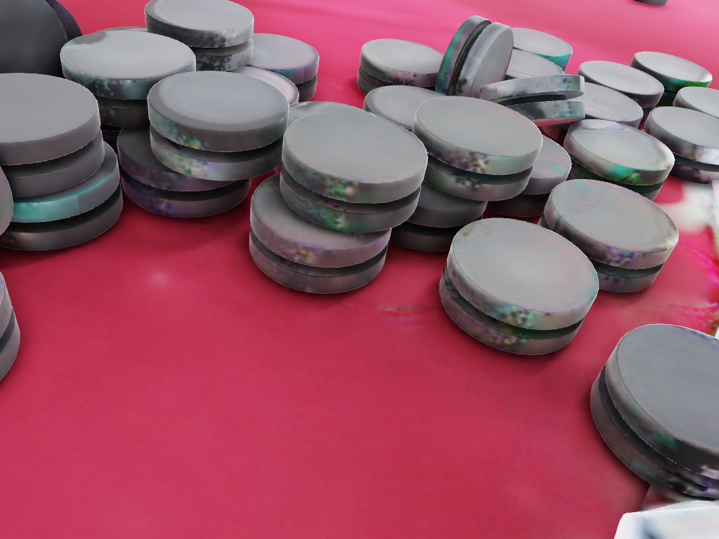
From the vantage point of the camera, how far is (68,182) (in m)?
0.128

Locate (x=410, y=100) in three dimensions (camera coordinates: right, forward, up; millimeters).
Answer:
(16, 192, 54)

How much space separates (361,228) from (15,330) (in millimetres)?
70

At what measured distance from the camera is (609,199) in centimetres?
16.1

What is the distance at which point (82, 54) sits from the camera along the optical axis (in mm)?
151

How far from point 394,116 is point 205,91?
5.9cm

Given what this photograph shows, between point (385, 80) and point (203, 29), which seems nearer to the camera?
point (203, 29)

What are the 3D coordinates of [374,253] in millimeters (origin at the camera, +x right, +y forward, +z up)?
(3, 134, 4)

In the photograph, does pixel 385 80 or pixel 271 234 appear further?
pixel 385 80

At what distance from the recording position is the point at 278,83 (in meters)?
0.186

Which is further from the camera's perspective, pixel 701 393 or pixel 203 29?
pixel 203 29

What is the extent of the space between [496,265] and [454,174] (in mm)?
29

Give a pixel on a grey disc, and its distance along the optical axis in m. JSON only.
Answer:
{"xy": [656, 399], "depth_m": 0.107}

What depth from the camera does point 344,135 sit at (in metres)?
0.139

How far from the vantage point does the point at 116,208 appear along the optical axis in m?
0.142

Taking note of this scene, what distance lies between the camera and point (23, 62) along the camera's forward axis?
150mm

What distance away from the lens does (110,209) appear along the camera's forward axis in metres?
0.139

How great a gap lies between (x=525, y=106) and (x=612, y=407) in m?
0.103
